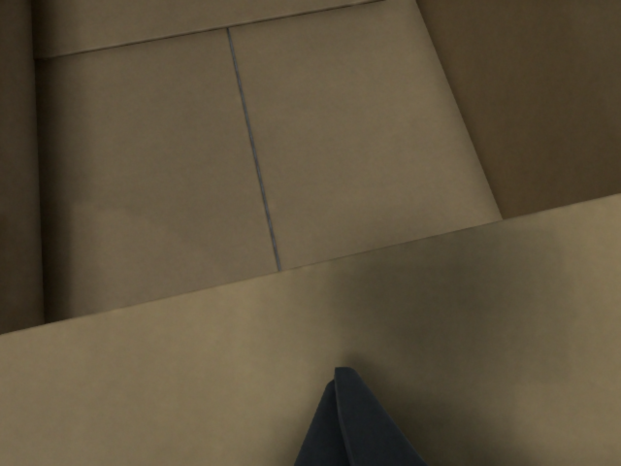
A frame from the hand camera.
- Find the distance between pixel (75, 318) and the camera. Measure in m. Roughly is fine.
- 0.12 meters
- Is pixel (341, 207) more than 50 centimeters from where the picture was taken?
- no
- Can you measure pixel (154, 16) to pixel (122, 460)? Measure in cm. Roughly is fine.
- 31 centimeters
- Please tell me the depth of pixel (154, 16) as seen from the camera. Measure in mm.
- 361 millimeters
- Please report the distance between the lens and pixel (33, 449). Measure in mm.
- 110 millimeters
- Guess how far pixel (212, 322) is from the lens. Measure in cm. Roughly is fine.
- 12 centimeters
